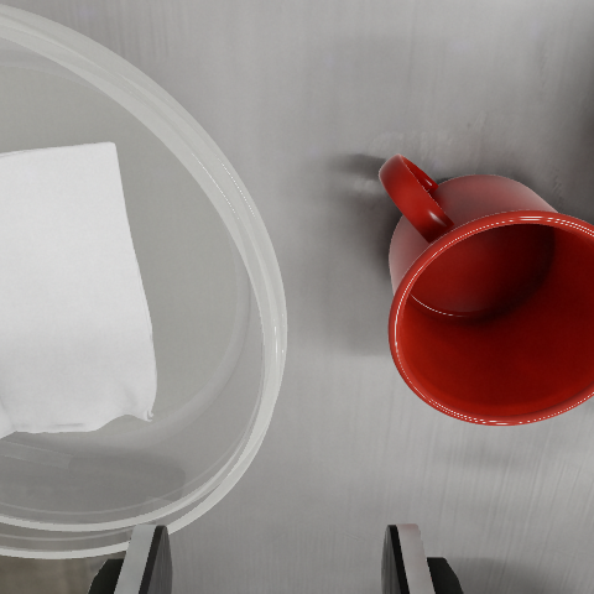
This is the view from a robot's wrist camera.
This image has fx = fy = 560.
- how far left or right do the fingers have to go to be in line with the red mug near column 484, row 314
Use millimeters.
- Roughly 107 millimeters to the right.
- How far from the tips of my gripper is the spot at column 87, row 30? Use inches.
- Approximately 9.2 inches.
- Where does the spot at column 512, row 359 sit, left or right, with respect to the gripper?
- Right, as far as I can tell.
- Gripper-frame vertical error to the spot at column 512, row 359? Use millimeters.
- The gripper's vertical error to the spot at column 512, row 359, expressed in its own frame, is 27 millimeters down.
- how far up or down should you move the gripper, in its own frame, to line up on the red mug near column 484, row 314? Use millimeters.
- You'd move 26 millimeters down.
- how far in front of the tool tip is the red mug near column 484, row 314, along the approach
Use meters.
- It's 0.166 meters.
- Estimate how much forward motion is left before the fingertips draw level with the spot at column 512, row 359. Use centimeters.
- About 12.4 centimeters, forward only.
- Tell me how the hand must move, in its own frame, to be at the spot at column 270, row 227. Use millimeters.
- Move 5 millimeters to the left, 18 millimeters up and 179 millimeters forward.
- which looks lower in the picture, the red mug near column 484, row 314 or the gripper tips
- The gripper tips are lower in the picture.
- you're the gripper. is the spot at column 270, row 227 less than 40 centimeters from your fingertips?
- yes
